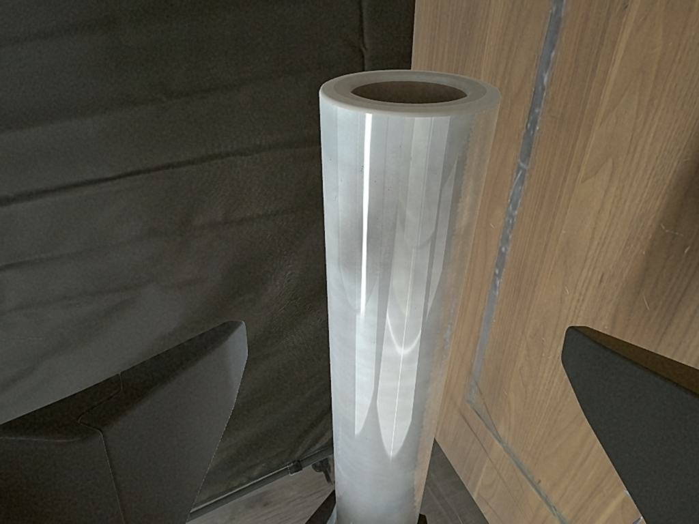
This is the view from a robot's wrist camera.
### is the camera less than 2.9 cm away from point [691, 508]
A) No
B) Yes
A) No

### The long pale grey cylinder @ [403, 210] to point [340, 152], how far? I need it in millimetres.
20 mm

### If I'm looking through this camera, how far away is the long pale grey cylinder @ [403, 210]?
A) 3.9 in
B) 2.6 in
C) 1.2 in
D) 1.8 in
A) 3.9 in

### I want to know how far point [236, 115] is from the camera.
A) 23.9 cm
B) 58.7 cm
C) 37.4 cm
B) 58.7 cm

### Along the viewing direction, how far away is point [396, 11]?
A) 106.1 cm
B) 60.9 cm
B) 60.9 cm

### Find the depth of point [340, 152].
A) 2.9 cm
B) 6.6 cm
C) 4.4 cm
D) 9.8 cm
D) 9.8 cm

